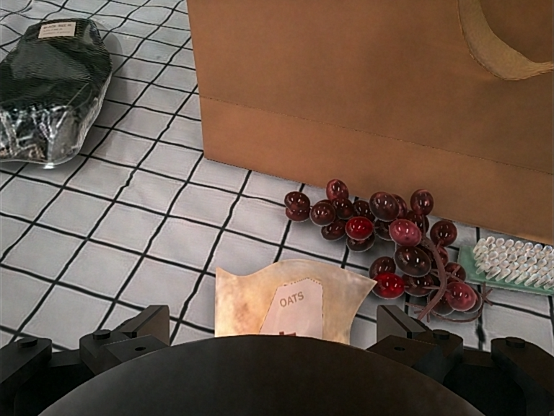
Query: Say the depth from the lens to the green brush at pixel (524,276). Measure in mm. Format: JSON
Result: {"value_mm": 259}
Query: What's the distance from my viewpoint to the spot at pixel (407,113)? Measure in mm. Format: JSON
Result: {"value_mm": 265}
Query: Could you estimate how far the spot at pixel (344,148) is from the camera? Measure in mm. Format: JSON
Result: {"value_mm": 300}
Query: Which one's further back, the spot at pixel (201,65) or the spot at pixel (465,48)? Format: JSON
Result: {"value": "spot at pixel (201,65)"}
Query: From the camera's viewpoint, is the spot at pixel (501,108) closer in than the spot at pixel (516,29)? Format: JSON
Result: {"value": false}
